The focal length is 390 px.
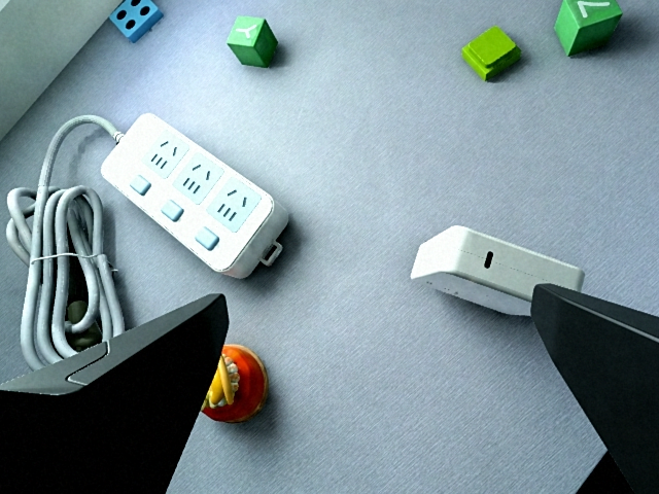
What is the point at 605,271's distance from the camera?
247 mm

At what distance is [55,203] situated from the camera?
35.2cm

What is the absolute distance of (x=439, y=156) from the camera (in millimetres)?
299

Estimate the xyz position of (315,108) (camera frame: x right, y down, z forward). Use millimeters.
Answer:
(-11, -120, 343)

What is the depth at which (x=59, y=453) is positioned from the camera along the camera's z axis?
0.06 metres

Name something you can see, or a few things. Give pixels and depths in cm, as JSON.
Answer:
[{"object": "blue brick plate", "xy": [144, 16], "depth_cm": 41.9}, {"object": "coiled power strip cable", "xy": [51, 223], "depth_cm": 34.4}, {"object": "green cube", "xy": [575, 20], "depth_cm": 26.6}, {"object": "lime green brick", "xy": [496, 54], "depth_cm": 29.1}, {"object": "white power strip", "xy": [232, 239], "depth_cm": 29.7}, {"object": "grey power strip cable", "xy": [87, 119], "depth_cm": 39.1}]

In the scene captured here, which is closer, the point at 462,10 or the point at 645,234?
the point at 645,234

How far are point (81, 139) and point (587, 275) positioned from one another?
46.9 centimetres

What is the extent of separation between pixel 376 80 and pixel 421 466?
0.970ft

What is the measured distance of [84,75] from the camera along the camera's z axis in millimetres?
437

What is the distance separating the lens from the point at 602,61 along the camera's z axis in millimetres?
281

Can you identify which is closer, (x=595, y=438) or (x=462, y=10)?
(x=595, y=438)

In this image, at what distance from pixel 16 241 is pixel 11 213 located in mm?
24

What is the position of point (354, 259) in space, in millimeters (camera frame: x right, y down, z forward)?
(20, 10, 299)

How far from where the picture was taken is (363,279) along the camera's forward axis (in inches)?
11.52

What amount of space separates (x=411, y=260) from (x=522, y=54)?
18.7cm

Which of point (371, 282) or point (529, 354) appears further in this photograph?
point (371, 282)

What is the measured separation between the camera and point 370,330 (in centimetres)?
28.2
